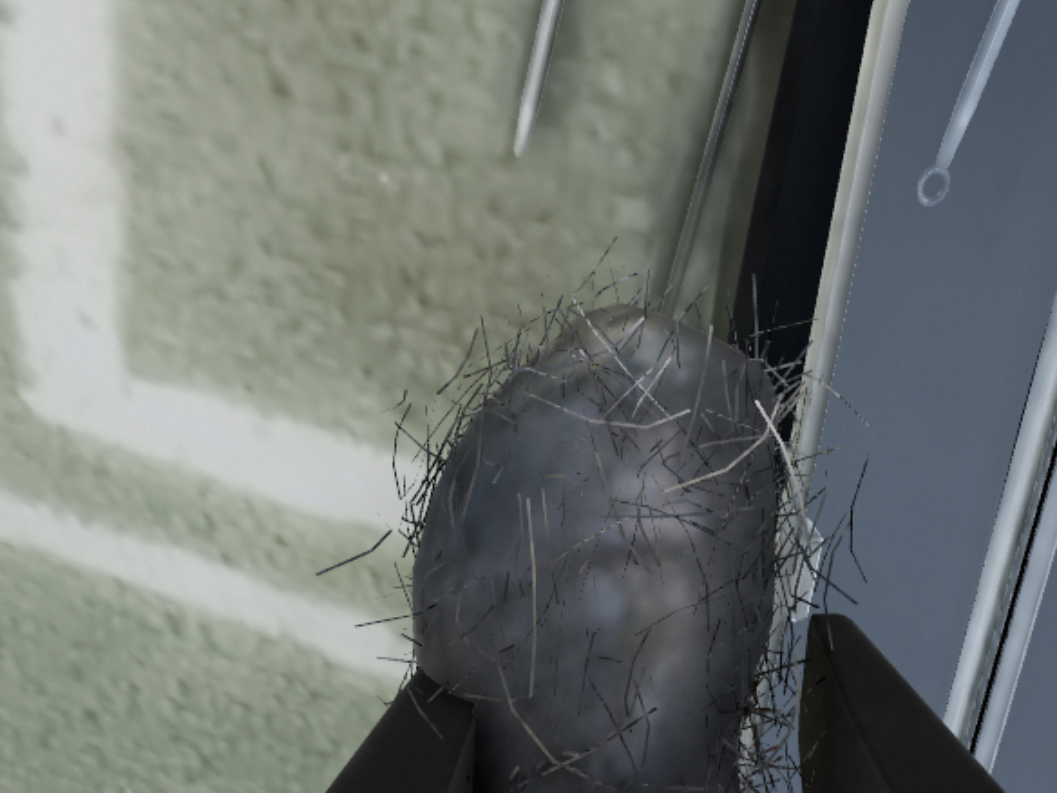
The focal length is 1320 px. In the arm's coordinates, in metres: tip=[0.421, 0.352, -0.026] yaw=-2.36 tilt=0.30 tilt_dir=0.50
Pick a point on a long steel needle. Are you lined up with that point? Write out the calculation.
Long steel needle: pixel (549, 29)
Where the gripper would land: (766, 394)
Error right in the image ≈ -0.028 m
Error up in the image ≈ 0.039 m
Image right, in the arm's axes = (cos(yaw), sin(yaw)) = (cos(-2.36), sin(-2.36)) = (-0.710, -0.704)
Image up, in the arm's axes = (-sin(yaw), cos(yaw)) = (0.704, -0.710)
Move = error right × image right + error up × image up = -0.028 × (-0.710, -0.704) + 0.039 × (0.704, -0.710) = (0.047, -0.008) m
Goal = tip + move = (0.421, 0.352) + (0.047, -0.008) = (0.468, 0.344) m
Distance to move = √(0.047² + (-0.008)²) = 0.048 m
Lined up (within 0.02 m)? 0.048 ≥ 0.02, so no
